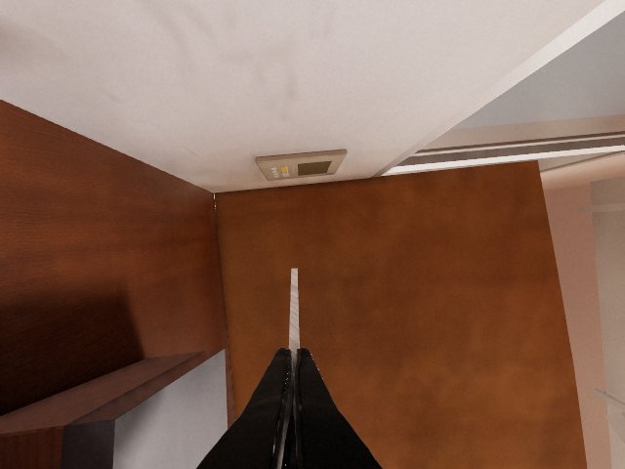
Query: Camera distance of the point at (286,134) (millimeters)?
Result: 277 mm
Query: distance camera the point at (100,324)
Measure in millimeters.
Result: 227 mm
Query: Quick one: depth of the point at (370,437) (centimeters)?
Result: 57.4 cm
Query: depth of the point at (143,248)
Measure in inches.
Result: 11.8 in
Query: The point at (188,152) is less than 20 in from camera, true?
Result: yes
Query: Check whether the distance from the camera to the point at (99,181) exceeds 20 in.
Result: no
